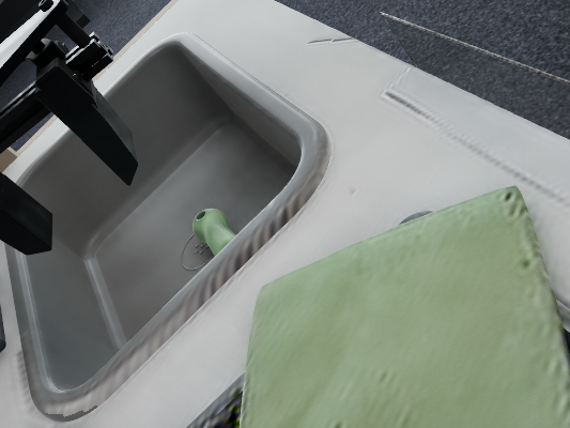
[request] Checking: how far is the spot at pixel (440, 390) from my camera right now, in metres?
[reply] Looks like 0.205 m.
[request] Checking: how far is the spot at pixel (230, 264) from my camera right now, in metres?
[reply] Looks like 0.302 m.
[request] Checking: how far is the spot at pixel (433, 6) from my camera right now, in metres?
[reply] Looks like 1.331 m.
